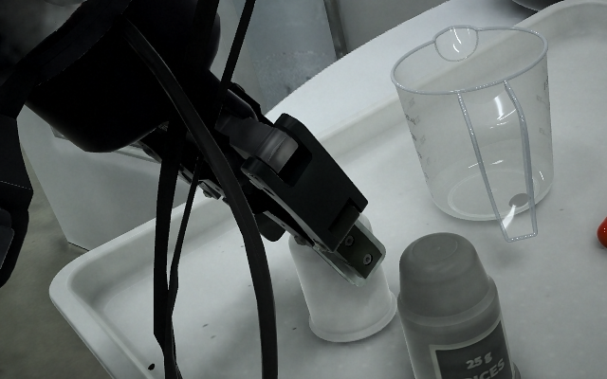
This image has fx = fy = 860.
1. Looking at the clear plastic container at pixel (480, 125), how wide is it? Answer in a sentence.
The clear plastic container at pixel (480, 125) is roughly 72 mm across.
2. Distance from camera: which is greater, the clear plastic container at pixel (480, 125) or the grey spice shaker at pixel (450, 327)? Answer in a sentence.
As for the clear plastic container at pixel (480, 125) and the grey spice shaker at pixel (450, 327), the farther away is the clear plastic container.
